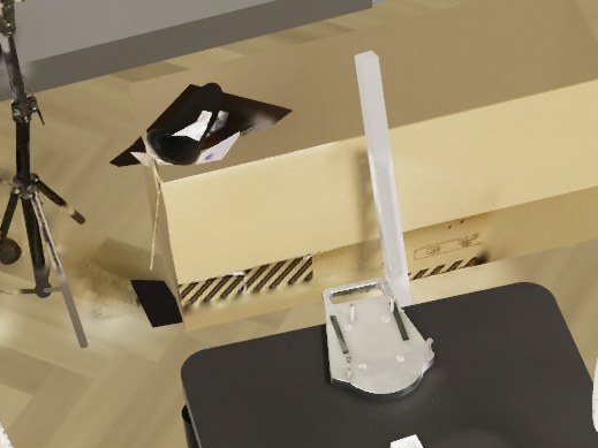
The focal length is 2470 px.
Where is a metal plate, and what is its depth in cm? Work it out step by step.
Position in the image: (393, 349)
Endpoints: (328, 345), (420, 335)
Size in pixels = √((420 - 328)² + (345 - 335)²) = 93 px
Real size ≈ 16.6 cm
Distance from the camera = focal length · real size / size in pixels = 2470 · 16.6 / 93 = 440.9 cm
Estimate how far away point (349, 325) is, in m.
4.448
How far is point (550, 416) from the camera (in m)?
4.301
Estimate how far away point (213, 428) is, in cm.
433.3
